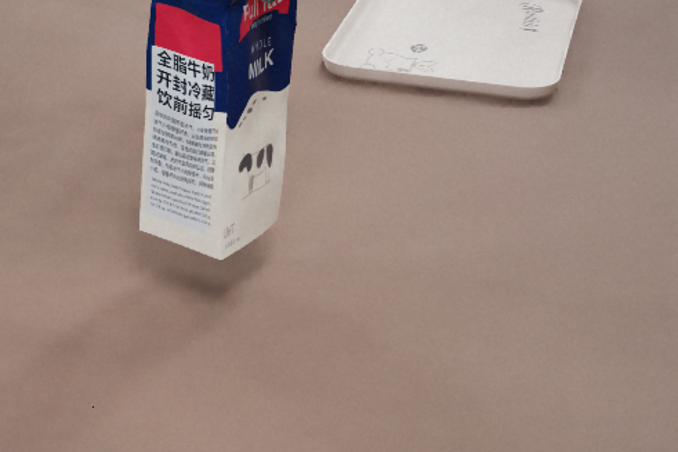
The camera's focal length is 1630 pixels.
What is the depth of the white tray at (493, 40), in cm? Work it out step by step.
True size ≈ 22.2 cm
Edge pixels: (345, 19), (568, 46)
Size in pixels = √((568 - 345)² + (46 - 19)²) = 225 px
Depth = focal length · true size / size in pixels = 1630 · 22.2 / 225 = 160.8 cm
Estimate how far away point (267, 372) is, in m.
1.056
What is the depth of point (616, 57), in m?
1.587
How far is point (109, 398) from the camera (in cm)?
102.4
